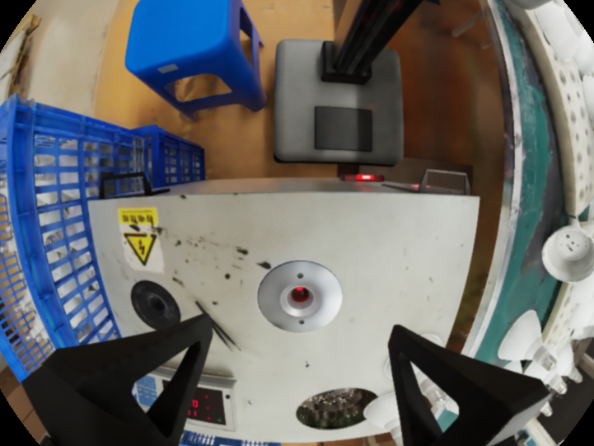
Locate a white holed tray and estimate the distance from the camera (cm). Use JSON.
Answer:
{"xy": [566, 187], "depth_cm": 21.4}

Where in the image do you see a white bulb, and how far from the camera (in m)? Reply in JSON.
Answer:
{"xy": [514, 342], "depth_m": 0.265}

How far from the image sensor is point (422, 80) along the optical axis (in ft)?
2.880

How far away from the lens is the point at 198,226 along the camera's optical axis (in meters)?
0.298

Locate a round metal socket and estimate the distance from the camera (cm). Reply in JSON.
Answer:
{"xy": [311, 314], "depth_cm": 32.6}

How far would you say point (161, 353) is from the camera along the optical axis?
0.062 meters

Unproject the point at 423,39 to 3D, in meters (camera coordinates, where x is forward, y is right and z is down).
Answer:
(0.823, 0.635, -0.925)

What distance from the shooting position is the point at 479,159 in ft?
3.160

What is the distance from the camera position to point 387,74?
697mm

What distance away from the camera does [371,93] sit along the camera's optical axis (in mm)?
715

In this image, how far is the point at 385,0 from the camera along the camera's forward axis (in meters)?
0.265

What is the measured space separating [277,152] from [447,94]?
0.918m

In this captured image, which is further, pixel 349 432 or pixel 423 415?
pixel 349 432

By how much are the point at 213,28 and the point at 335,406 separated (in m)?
0.962

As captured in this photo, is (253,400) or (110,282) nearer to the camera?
(110,282)

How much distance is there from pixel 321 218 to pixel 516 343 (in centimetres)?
44.0

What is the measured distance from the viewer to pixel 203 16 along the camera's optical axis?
38.4cm

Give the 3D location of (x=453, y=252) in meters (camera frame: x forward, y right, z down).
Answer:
(0.311, 0.243, 0.047)

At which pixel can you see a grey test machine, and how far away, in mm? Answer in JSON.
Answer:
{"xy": [198, 225], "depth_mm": 297}

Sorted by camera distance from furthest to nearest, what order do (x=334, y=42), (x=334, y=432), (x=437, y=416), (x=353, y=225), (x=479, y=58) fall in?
(x=479, y=58), (x=334, y=42), (x=334, y=432), (x=437, y=416), (x=353, y=225)

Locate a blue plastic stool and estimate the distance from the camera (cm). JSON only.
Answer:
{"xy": [161, 21], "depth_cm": 37.8}

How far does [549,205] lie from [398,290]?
0.313m
